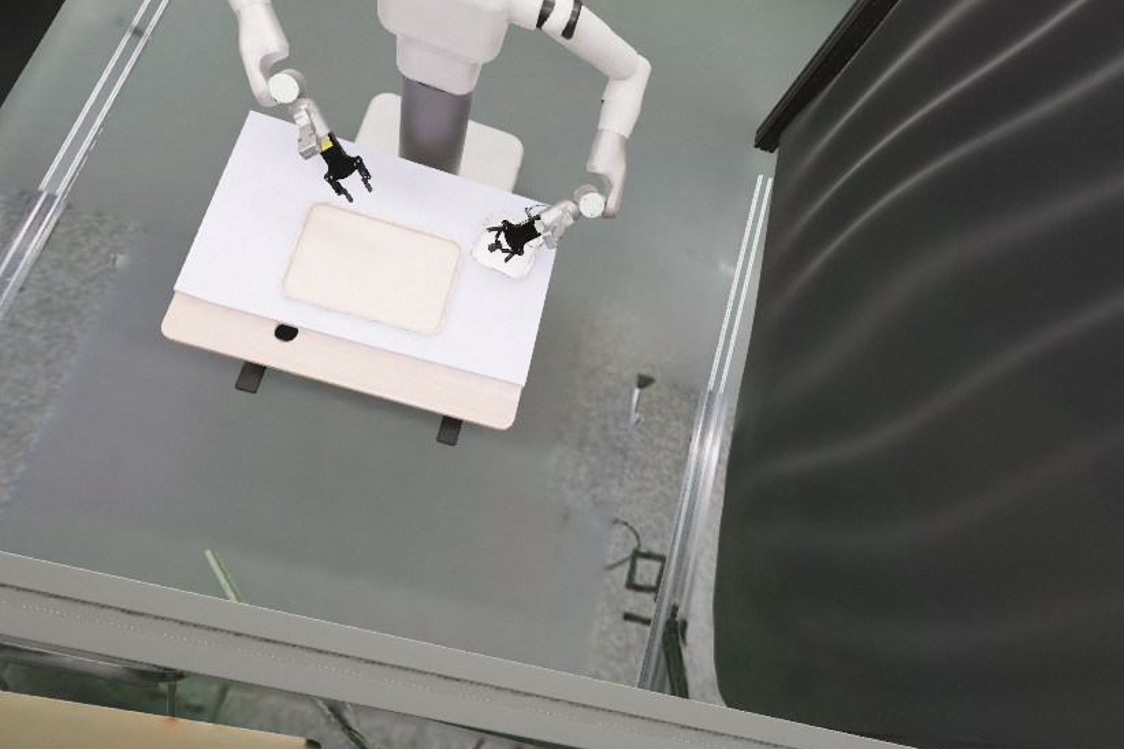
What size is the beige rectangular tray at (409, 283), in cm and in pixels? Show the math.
Real size ≈ 37.6 cm
Opposite edges: (294, 245), (452, 292)
Size in the image = √((452 − 294)² + (292 − 245)²) = 165 px
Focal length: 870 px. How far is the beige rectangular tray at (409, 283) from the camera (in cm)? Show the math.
Distance = focal length × real size ÷ size in the image = 870 × 37.6 ÷ 165 = 198.3 cm
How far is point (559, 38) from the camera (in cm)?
181.9
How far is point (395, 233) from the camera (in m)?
2.13
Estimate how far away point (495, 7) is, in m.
1.70
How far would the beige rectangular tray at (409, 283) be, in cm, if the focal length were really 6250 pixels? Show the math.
Distance = focal length × real size ÷ size in the image = 6250 × 37.6 ÷ 165 = 1424.2 cm
